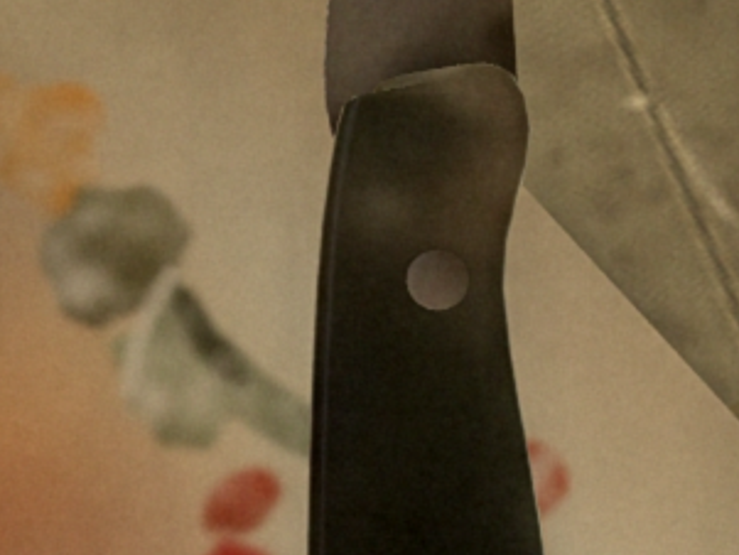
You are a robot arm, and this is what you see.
[request] Is distance camera to point (347, 178) smaller than 10 inches? True or false?
[reply] true
[request] Give me the difference in range between point (69, 327) and point (379, 55), the first being farther. I need it in inches. A rough figure will do.
[reply] 3 inches
[request] Depth of point (263, 50) from the viewer (inches)? A rough figure will do.
[reply] 9 inches
[request] I want to know how far point (479, 207) is from the camera. I need it in inches. A rough figure will do.
[reply] 4 inches
